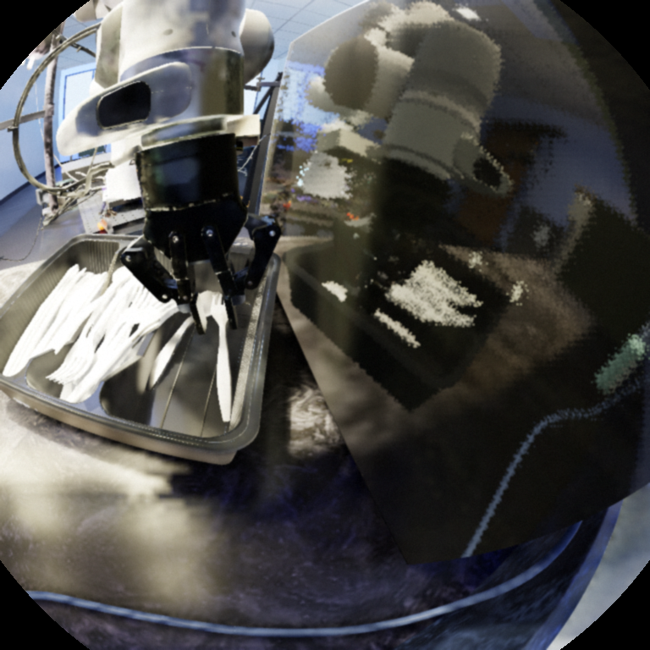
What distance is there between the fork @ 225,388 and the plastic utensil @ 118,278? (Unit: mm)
183
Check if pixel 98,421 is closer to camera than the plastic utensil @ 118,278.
Yes.
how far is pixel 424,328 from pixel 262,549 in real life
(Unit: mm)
185
